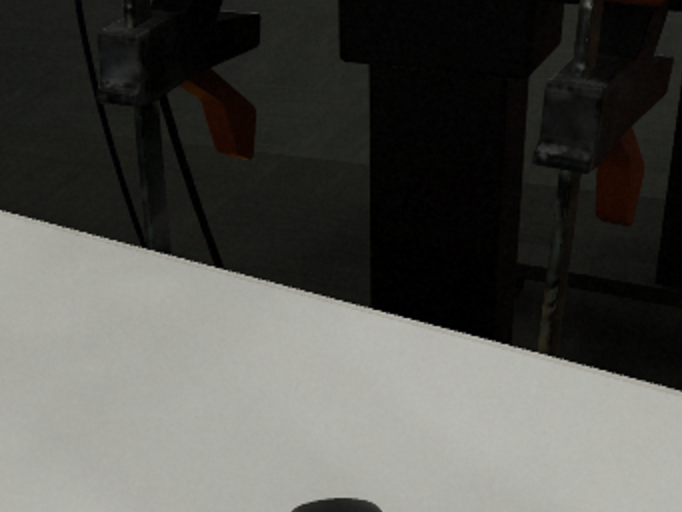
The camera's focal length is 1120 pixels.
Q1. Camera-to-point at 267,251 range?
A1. Around 2000 mm.

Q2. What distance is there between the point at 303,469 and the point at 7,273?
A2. Approximately 157 mm.

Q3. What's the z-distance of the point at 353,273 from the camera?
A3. Roughly 1920 mm.

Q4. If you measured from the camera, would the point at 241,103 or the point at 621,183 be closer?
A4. The closer one is the point at 621,183.

